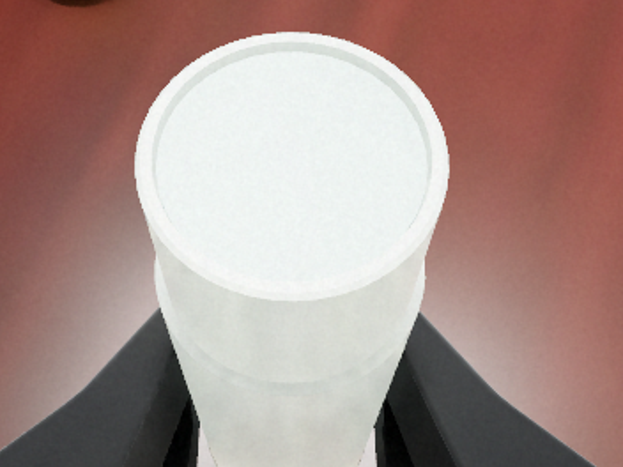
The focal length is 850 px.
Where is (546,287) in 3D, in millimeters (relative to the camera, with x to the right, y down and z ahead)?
(51, 12, 188)

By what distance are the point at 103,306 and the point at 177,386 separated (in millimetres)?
94

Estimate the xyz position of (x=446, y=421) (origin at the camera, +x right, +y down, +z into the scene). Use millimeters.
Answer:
(12, 16, 76)

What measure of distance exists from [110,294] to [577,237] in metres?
0.104

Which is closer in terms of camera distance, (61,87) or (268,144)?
(268,144)

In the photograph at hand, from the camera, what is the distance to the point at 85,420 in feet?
0.244

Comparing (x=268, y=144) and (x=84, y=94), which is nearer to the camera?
(x=268, y=144)

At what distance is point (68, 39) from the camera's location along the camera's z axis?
213 mm

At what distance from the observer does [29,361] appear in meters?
0.176

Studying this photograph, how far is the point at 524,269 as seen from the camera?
0.621 feet

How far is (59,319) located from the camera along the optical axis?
0.180 metres

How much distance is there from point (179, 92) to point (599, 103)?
16.8cm

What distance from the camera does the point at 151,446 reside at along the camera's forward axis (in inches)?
3.12

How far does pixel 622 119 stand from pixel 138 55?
11.9 centimetres

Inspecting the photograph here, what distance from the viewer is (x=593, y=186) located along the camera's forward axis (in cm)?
19.9

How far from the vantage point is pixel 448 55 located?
0.214 metres

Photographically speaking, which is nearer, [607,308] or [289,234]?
[289,234]
